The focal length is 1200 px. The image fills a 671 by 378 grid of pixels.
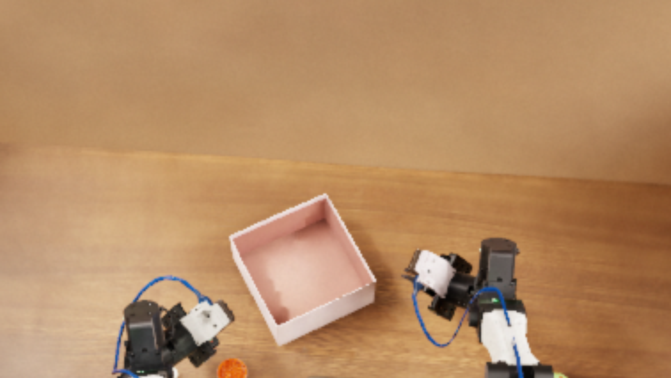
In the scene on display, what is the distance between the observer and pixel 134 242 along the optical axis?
2.180 meters

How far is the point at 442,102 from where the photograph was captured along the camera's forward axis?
204.2 cm

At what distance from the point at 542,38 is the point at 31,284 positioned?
0.996 m

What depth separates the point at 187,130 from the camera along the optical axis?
219.3cm

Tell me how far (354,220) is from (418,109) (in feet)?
0.864

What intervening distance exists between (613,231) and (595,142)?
18.0cm

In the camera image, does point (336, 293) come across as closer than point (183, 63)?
No

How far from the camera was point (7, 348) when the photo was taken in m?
2.079

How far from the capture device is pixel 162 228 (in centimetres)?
219.4

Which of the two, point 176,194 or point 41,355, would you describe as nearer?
point 41,355

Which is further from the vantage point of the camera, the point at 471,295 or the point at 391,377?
the point at 391,377

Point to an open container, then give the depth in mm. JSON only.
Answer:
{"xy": [323, 272], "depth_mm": 2153}

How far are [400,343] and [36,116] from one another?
78.0 centimetres

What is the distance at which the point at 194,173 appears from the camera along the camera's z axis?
2.249 m

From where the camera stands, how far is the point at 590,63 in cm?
191.4

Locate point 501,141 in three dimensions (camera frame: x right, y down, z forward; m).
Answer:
(0.296, -0.085, 2.147)

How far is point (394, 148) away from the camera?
219.3 centimetres

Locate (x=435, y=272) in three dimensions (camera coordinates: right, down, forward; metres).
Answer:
(0.162, 0.135, 1.931)
